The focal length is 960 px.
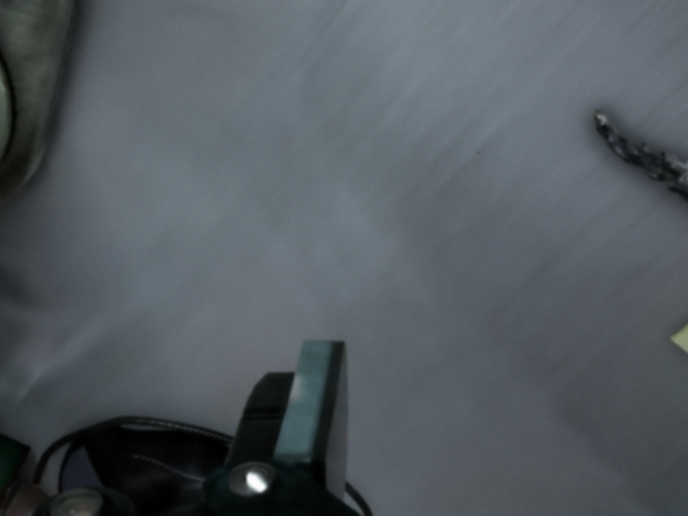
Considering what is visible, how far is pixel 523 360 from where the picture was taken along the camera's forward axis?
23.09 inches

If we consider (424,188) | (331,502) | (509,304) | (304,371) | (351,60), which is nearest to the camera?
(331,502)

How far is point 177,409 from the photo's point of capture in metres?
0.642

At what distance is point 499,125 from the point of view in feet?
1.662

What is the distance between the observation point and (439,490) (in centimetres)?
65.3

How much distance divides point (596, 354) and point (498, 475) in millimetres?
117

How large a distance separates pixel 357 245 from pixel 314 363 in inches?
16.49

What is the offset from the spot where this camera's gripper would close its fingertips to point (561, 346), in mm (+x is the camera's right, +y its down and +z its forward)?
(87, 36, 415)

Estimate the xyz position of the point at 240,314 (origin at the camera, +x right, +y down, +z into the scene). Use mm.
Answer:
(-64, 35, 594)

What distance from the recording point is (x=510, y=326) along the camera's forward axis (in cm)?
57.4

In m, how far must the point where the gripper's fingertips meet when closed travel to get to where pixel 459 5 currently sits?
0.344

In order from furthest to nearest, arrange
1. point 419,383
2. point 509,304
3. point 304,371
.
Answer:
point 419,383, point 509,304, point 304,371

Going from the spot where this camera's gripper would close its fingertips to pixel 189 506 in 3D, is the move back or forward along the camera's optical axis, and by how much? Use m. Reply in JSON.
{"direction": "back", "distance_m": 0.050}

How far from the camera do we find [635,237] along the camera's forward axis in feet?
1.746

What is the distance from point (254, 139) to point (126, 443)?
0.239 meters

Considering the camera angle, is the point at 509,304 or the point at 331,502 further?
the point at 509,304

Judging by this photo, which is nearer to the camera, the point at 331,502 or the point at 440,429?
the point at 331,502

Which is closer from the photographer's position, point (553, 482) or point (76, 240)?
point (76, 240)

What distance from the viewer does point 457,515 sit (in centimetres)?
66.4

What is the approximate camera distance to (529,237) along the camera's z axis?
54.0cm

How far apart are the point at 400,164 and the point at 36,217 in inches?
8.64

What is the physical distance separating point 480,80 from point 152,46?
0.565 ft

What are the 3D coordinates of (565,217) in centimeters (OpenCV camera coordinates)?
(12.3, -2.3, 53.1)

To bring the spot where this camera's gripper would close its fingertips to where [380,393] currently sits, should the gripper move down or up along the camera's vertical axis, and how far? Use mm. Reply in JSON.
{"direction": "down", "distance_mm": 69}

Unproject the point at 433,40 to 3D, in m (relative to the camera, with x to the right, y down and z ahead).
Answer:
(0.045, -0.110, 0.487)

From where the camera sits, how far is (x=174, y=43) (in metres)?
0.505

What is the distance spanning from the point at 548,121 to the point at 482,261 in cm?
9.4
